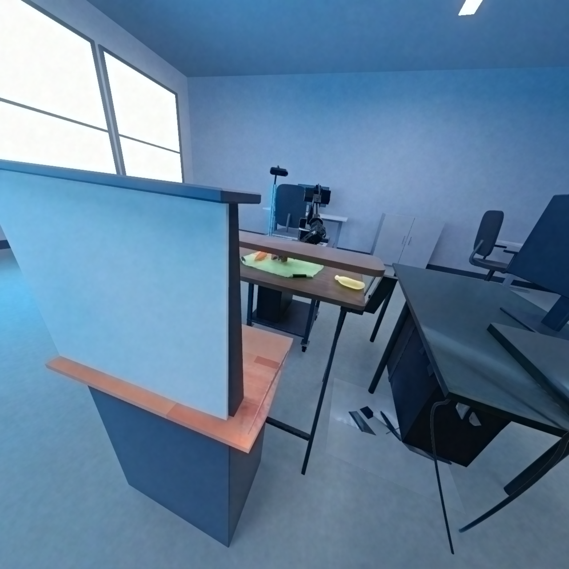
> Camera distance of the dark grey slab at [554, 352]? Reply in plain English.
Roughly 533 mm from the viewpoint.
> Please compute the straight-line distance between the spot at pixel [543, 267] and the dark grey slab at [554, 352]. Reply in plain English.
That's roughly 424 mm.
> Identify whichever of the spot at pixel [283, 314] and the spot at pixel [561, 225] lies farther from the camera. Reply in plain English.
The spot at pixel [283, 314] is the farther one.
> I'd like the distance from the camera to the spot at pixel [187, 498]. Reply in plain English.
Looks like 538 mm.
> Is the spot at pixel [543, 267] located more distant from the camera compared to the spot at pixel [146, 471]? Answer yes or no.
Yes
